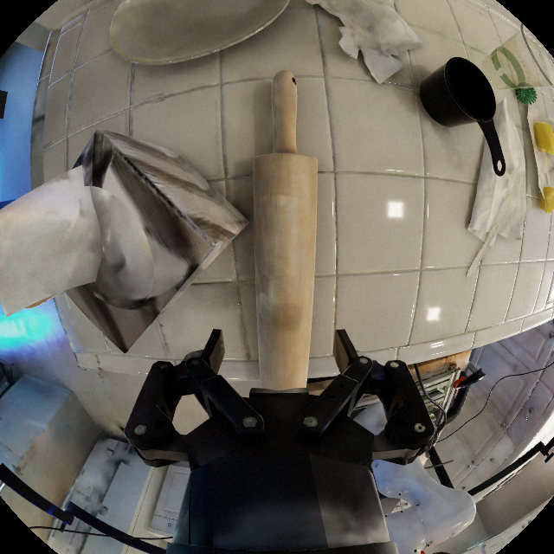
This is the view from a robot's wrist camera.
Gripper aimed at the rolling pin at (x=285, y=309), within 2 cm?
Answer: Yes.
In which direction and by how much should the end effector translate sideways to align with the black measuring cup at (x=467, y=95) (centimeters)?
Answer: 23 cm right.
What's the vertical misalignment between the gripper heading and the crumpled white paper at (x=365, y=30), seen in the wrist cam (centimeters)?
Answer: 31 cm up.
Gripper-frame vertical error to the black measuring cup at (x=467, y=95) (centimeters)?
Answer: 25 cm up.
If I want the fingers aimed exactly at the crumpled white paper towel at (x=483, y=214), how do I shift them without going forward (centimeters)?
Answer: 26 cm right and 11 cm up.
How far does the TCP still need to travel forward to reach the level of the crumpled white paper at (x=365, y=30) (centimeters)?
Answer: 8 cm.
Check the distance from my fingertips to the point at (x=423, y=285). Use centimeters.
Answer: 20 cm.
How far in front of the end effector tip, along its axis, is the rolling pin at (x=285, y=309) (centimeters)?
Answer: 3 cm.
